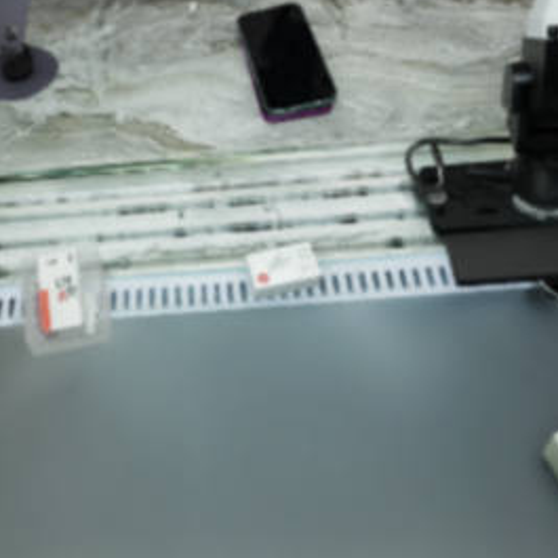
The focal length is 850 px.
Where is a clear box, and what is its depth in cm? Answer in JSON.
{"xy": [51, 314], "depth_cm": 68.9}
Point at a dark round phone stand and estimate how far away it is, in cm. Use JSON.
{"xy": [3, 72], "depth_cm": 91.2}
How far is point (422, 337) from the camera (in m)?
0.67
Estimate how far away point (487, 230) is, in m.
0.71
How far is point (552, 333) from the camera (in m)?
0.66
